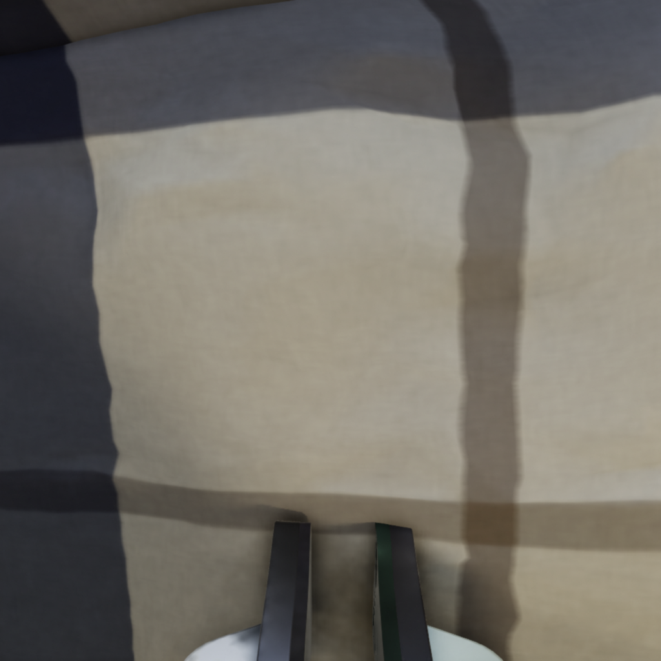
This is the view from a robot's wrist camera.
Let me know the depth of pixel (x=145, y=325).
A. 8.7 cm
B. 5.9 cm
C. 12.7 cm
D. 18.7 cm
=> C
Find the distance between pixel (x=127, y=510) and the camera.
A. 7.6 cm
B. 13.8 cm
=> B
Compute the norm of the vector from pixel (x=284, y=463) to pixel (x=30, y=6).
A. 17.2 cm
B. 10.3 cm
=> B
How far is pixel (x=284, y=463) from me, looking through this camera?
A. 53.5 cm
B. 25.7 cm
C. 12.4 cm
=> C
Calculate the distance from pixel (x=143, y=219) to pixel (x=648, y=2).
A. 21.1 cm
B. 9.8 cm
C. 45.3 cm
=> B
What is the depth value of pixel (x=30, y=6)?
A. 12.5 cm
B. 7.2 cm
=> A
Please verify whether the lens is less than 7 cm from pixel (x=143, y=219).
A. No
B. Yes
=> A
